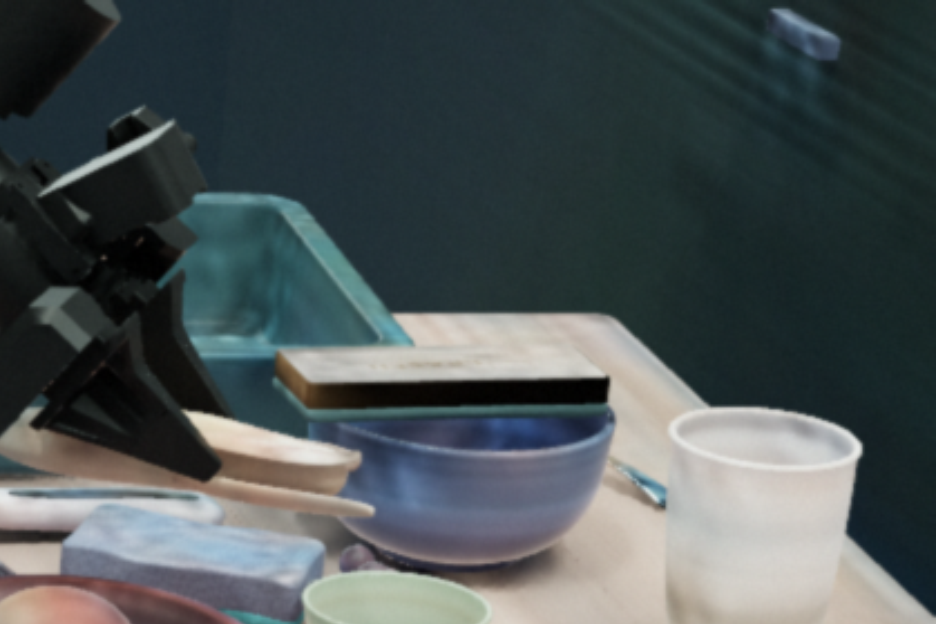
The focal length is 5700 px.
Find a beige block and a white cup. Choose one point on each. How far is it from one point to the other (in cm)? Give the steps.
Beige block: at (414, 374), depth ≈ 263.2 cm
White cup: at (774, 555), depth ≈ 249.1 cm
Difference in the image plane ≈ 17.2 cm
Depth difference = 263.2 - 249.1 = 14.1 cm
Total distance = √(difference in the image plane² + depth difference²) = √(17.2² + 14.1²) = 22.2 cm
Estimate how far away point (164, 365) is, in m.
2.385
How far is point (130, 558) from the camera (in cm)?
256.7
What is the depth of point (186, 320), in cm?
297.9
